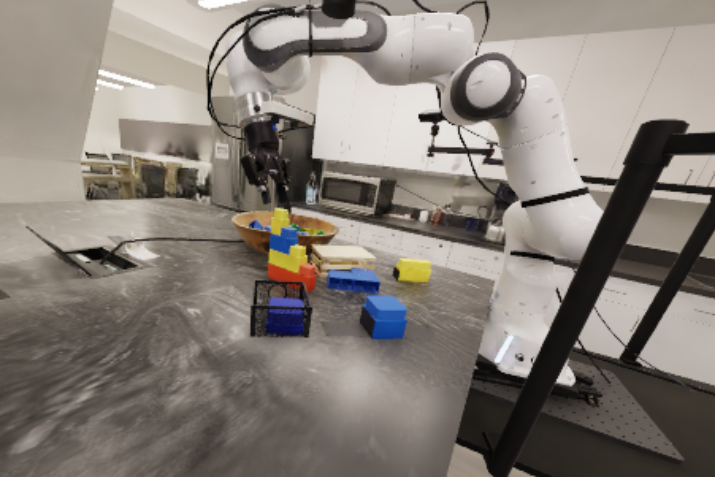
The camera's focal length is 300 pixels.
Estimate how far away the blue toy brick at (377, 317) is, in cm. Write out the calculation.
Actual size ≈ 8.4 cm
Edge pixels: (360, 317), (405, 317)
Size in the image = 405 − 360 = 45 px
Distance from the camera = focal length × actual size ÷ size in the image = 300 × 8.4 ÷ 45 = 56.0 cm
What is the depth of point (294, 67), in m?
0.584
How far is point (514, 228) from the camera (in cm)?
68.6
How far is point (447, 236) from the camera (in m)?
2.321
